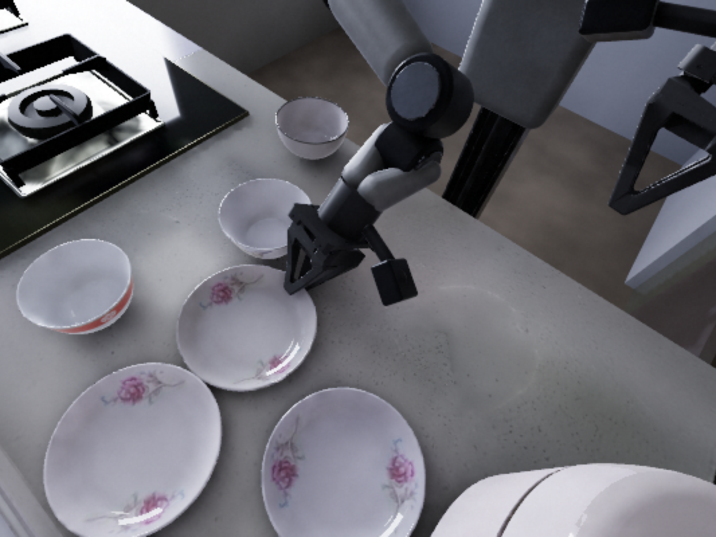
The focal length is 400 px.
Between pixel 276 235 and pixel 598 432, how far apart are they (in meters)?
0.440

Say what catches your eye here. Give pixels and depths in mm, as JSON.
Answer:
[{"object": "white bowl", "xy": [317, 128], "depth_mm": 652}, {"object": "black kitchen equipment", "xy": [53, 50], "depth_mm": 613}, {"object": "white flower plate", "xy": [243, 351], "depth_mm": 439}]

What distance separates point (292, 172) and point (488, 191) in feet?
1.783

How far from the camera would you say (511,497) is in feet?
0.881

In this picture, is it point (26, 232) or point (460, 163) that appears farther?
point (460, 163)

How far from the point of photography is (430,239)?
570mm

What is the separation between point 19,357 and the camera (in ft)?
1.343

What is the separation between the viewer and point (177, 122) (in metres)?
0.625

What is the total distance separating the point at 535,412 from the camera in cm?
45.3

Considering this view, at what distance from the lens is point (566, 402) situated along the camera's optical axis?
1.525 ft

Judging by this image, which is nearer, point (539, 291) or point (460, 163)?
point (539, 291)

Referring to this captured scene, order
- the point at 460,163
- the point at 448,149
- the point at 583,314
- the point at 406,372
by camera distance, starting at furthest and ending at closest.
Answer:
1. the point at 448,149
2. the point at 460,163
3. the point at 583,314
4. the point at 406,372

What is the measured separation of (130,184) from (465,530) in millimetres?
571

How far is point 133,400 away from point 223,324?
0.383 feet

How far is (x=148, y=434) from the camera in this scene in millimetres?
381

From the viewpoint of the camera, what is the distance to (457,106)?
0.349m

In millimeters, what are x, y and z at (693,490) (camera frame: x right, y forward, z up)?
(171, 213, -114)

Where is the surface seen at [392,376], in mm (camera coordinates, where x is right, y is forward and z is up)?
(39, 454, -122)
